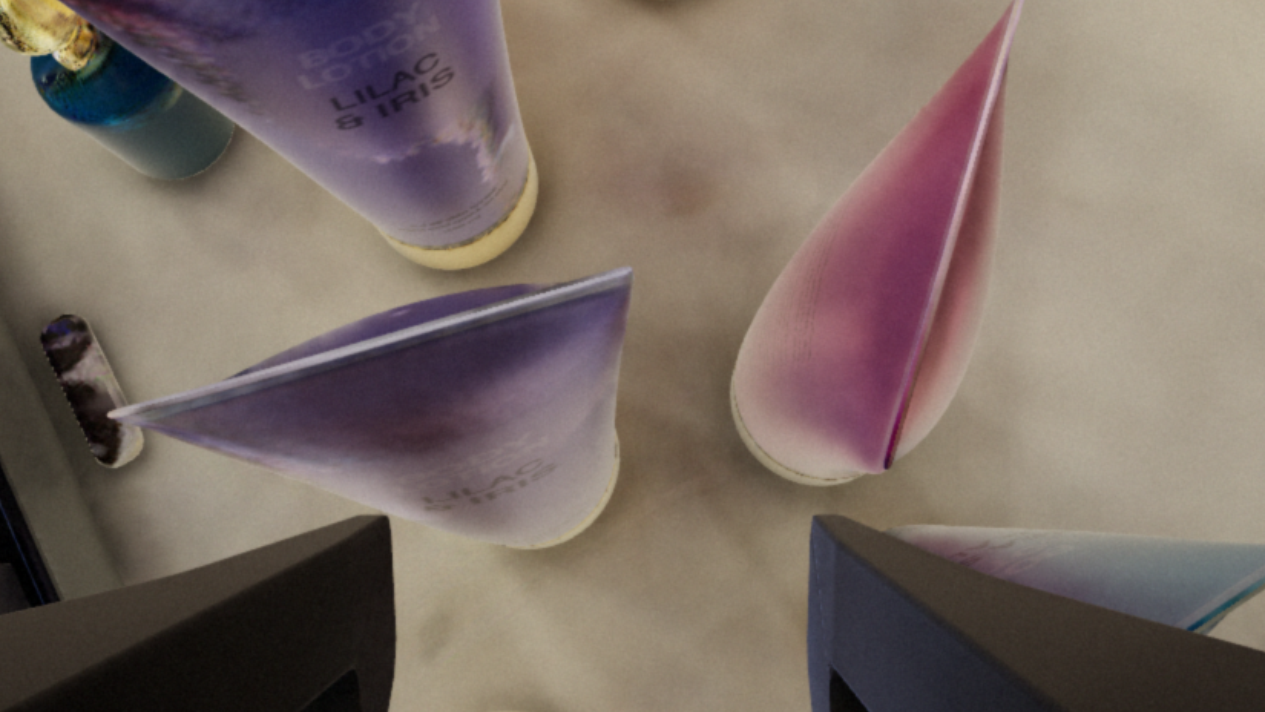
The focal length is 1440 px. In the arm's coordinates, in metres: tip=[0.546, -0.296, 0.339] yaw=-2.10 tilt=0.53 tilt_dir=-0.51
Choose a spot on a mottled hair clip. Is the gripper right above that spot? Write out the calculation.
Mottled hair clip: pixel (78, 385)
Going straight down, the gripper lands at: (651, 582)
Error right in the image ≈ -0.154 m
Error up in the image ≈ 0.052 m
Image right, in the arm's axes = (cos(yaw), sin(yaw)) = (cos(-2.10), sin(-2.10)) = (-0.505, -0.863)
Image up, in the arm's axes = (-sin(yaw), cos(yaw)) = (0.863, -0.505)
Move = error right × image right + error up × image up = -0.154 × (-0.505, -0.863) + 0.052 × (0.863, -0.505) = (0.123, 0.107) m
New position = tip + move = (0.546, -0.296) + (0.123, 0.107) = (0.669, -0.189) m
Distance to move = √(0.123² + 0.107²) = 0.163 m
Lined up (within 0.02 m)? 0.163 ≥ 0.02, so no
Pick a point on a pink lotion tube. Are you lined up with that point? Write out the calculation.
Pink lotion tube: pixel (822, 408)
Going straight down, the gripper lands at: (651, 582)
Error right in the image ≈ 0.030 m
Error up in the image ≈ 0.027 m
Image right, in the arm's axes = (cos(yaw), sin(yaw)) = (cos(-2.10), sin(-2.10)) = (-0.505, -0.863)
Image up, in the arm's axes = (-sin(yaw), cos(yaw)) = (0.863, -0.505)
Move = error right × image right + error up × image up = 0.030 × (-0.505, -0.863) + 0.027 × (0.863, -0.505) = (0.008, -0.040) m
New position = tip + move = (0.546, -0.296) + (0.008, -0.040) = (0.554, -0.336) m
Distance to move = √(0.008² + (-0.040)²) = 0.041 m
Lined up (within 0.02 m)? 0.041 ≥ 0.02, so no
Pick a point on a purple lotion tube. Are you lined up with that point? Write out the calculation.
Purple lotion tube: pixel (397, 396)
Going straight down, the gripper lands at: (651, 582)
Error right in the image ≈ -0.034 m
Error up in the image ≈ 0.026 m
Image right, in the arm's axes = (cos(yaw), sin(yaw)) = (cos(-2.10), sin(-2.10)) = (-0.505, -0.863)
Image up, in the arm's axes = (-sin(yaw), cos(yaw)) = (0.863, -0.505)
Move = error right × image right + error up × image up = -0.034 × (-0.505, -0.863) + 0.026 × (0.863, -0.505) = (0.040, 0.016) m
New position = tip + move = (0.546, -0.296) + (0.040, 0.016) = (0.586, -0.280) m
Distance to move = √(0.040² + 0.016²) = 0.043 m
Lined up (within 0.02 m)? 0.043 ≥ 0.02, so no
